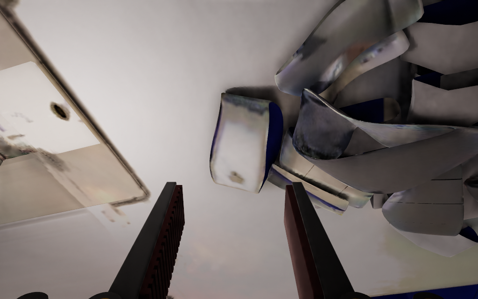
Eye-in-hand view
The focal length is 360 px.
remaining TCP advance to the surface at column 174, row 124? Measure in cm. 7.8cm in the pointing direction.
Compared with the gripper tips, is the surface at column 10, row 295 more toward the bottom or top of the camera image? The surface at column 10, row 295 is nearer the bottom of the camera image than the gripper tips.
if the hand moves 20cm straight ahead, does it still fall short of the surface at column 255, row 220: No
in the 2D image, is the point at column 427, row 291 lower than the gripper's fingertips Yes.
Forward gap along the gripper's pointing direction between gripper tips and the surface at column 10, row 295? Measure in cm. 18.4cm along the approach axis.
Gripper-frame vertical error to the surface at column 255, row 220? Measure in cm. Just 9.2cm down.
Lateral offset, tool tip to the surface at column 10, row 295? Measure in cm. About 27.5cm left, I think.
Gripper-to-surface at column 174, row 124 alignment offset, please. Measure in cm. Adjust 4.1cm left and 1.3cm up.
